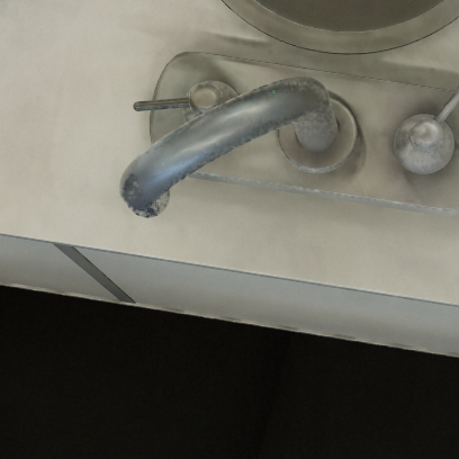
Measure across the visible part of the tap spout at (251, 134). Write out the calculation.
Actual span ≈ 9.7 cm
Opposite edges: (119, 186), (331, 103)
Apparent span = √((331 − 119)² + (186 − 103)²) = 228 px
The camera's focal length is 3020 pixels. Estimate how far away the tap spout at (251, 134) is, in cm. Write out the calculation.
Depth = focal length × actual span / apparent span = 3020 × 9.7 / 228 = 128.5 cm
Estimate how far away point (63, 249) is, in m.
1.489
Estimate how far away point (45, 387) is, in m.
1.830
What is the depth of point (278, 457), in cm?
185.1
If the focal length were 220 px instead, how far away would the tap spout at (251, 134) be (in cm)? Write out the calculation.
Depth = focal length × actual span / apparent span = 220 × 9.7 / 228 = 9.4 cm
